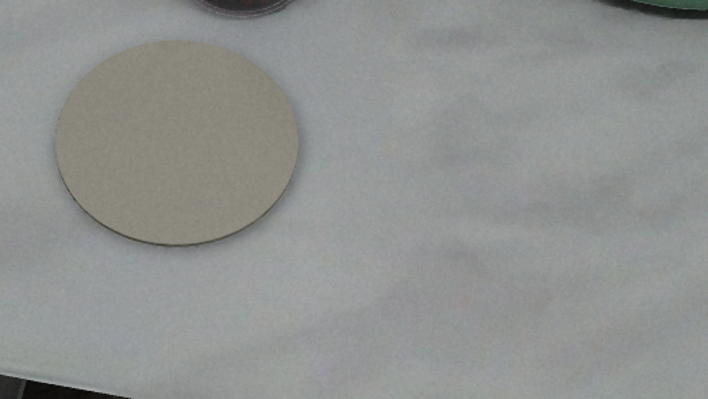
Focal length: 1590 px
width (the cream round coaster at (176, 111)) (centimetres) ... 12.5
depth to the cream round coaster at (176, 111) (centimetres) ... 83.2
